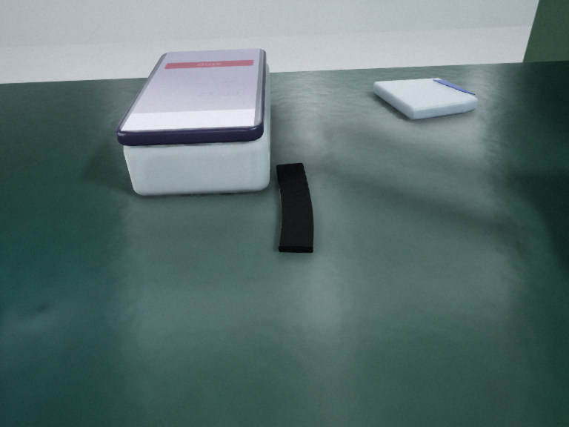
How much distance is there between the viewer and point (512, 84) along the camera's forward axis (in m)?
0.37

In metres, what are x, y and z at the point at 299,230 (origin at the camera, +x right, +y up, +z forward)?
(0.007, -0.008, 0.221)

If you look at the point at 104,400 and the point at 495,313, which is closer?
the point at 104,400

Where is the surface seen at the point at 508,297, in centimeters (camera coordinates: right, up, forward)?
(9.1, -3.4, 18.8)

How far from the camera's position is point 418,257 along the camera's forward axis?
8.24 inches

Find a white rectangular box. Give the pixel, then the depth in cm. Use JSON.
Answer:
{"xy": [183, 164], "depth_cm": 24.2}

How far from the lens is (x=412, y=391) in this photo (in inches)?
6.13

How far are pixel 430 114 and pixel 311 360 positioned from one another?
0.711 feet

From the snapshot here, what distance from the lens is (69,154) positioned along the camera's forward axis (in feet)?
0.98

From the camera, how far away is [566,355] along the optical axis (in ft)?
0.54

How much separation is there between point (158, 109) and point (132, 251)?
82mm

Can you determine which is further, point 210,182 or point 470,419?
point 210,182

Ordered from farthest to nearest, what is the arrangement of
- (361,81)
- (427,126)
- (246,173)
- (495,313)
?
(361,81) > (427,126) > (246,173) > (495,313)

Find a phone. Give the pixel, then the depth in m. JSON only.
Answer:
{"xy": [170, 108], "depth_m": 0.254}

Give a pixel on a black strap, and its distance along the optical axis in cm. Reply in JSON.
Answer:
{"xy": [295, 221], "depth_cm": 22.7}

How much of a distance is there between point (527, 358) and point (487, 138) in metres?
0.17

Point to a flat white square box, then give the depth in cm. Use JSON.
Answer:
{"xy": [415, 107], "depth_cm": 31.7}

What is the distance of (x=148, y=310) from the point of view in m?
0.19

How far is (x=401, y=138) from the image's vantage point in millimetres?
303

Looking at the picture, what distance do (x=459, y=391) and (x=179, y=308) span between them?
0.358 ft

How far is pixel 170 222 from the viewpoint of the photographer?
23.7 centimetres
